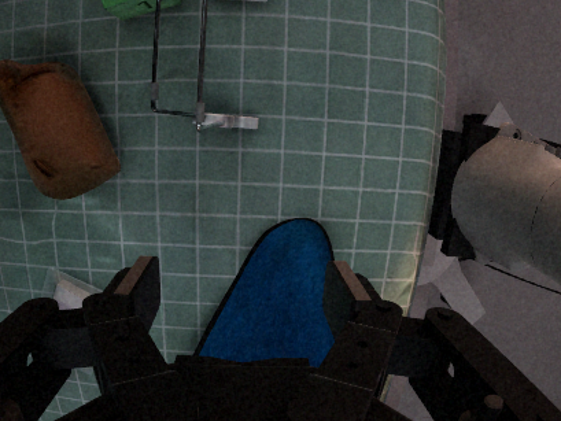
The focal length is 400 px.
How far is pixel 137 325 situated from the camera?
0.084 metres

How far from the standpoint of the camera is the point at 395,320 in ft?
0.343

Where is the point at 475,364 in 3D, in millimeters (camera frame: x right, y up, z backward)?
(48, -36, -83)

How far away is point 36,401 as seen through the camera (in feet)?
0.266

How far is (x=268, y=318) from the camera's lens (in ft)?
1.527

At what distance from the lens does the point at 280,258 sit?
43.7 cm

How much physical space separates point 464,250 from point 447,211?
0.179ft

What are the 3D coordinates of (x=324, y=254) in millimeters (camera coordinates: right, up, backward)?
(50, -49, -441)

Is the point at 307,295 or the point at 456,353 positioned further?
the point at 307,295

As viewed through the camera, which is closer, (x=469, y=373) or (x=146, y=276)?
(x=469, y=373)

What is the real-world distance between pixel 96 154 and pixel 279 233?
0.717 ft

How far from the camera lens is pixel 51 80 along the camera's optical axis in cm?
33.8

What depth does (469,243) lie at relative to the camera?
18.73 inches

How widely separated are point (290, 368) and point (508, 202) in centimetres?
37.2

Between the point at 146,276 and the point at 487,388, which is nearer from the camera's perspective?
the point at 487,388

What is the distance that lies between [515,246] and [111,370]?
40.8 centimetres

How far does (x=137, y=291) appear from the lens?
4.59 inches
